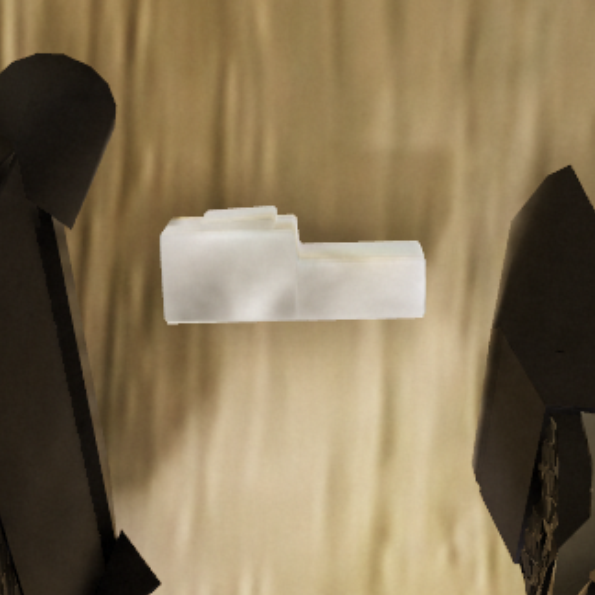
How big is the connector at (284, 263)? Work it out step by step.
Actual span ≈ 2.5 cm
Edges: (161, 266), (423, 260)
Span in the image = √((423 - 161)² + (266 - 260)²) = 262 px
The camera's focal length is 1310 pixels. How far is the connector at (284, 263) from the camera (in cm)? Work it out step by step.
Depth = focal length · actual span / span in the image = 1310 · 2.5 / 262 = 12.5 cm
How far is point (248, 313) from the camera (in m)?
0.129
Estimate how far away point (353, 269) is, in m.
0.127
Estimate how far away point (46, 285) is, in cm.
10.6
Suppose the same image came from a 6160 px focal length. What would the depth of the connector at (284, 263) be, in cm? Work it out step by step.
Depth = focal length · actual span / span in the image = 6160 · 2.5 / 262 = 58.8 cm
